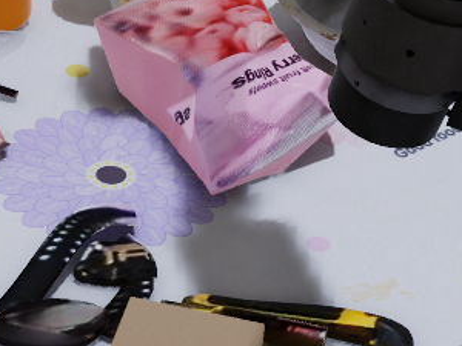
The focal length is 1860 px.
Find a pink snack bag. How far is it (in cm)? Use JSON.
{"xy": [184, 62], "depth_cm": 131.8}
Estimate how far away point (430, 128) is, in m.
1.01
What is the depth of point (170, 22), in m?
1.35
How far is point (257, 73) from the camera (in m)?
1.31
